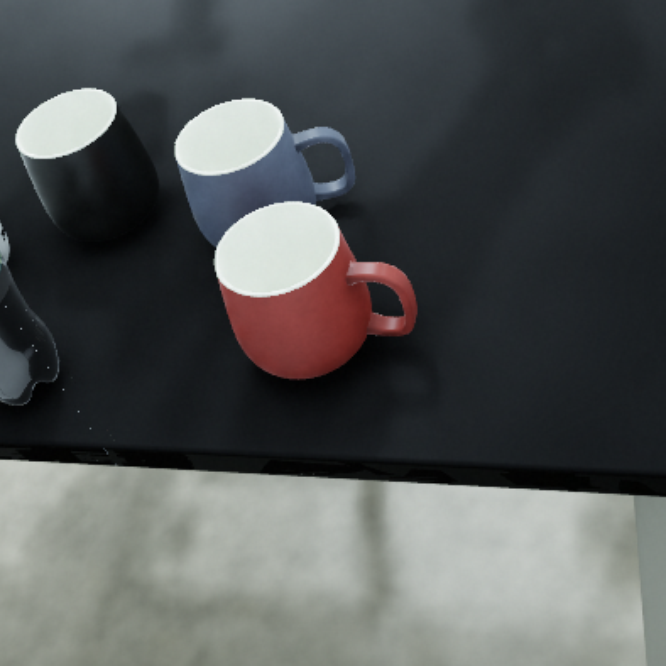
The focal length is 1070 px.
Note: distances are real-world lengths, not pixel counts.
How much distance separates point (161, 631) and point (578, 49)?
0.98 metres

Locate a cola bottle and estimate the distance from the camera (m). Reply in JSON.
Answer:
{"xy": [5, 355], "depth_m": 0.714}

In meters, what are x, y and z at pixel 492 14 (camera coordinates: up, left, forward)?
(0.278, -0.139, 0.925)

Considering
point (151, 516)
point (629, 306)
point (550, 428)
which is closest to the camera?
point (550, 428)

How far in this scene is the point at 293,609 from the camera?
4.752 ft

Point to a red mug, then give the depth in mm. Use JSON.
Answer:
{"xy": [316, 301], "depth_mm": 650}

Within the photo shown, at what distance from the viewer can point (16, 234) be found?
2.910ft

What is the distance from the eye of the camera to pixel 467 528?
1.46m

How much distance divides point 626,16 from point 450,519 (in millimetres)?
797

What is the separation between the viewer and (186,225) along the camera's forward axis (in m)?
0.84

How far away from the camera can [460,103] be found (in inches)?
33.68

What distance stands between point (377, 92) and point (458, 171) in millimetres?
133

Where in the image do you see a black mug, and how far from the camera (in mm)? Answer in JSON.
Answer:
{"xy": [92, 169], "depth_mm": 793}

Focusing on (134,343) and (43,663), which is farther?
(43,663)

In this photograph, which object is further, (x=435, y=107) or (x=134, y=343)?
(x=435, y=107)

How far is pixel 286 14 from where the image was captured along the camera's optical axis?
100.6 cm

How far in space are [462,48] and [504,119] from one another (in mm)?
108

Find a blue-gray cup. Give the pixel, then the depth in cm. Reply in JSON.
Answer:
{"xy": [225, 163], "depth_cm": 82.1}

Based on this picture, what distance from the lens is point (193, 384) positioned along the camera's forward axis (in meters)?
0.73

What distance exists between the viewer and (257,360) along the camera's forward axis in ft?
2.27

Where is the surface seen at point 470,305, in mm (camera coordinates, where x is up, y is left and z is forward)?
(19, -92, 715)
